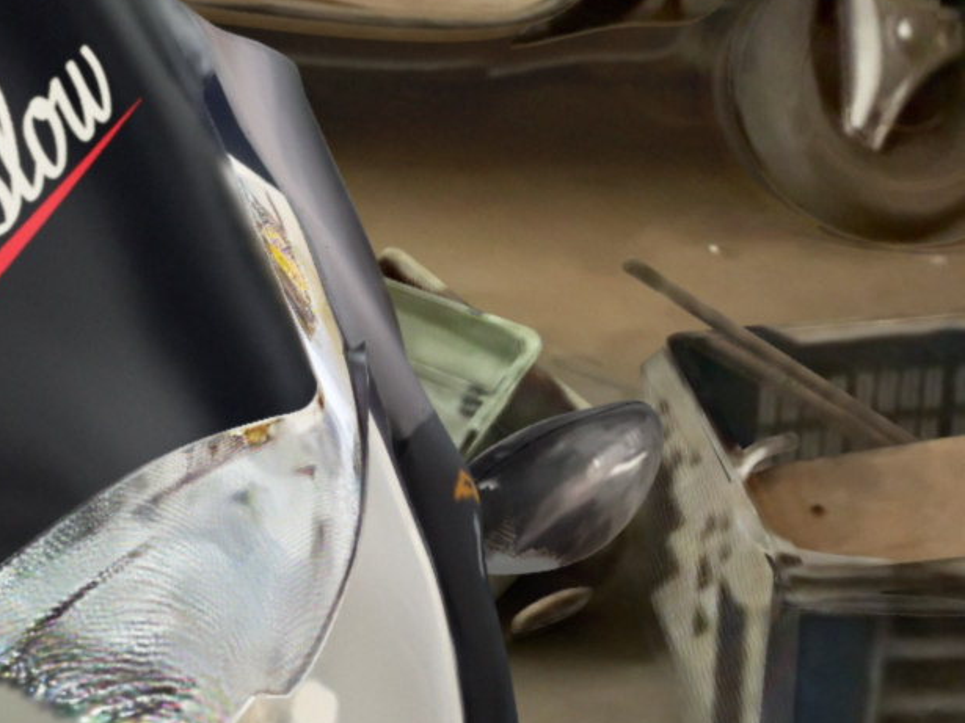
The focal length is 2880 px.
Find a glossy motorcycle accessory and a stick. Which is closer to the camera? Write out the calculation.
Glossy motorcycle accessory: at (548, 472), depth: about 109.8 cm
Stick: at (777, 356), depth: about 264.3 cm
Comparison: 109.8 < 264.3
Closer to the camera: glossy motorcycle accessory
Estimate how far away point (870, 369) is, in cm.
278.4
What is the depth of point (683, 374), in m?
2.668
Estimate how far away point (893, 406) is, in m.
2.809
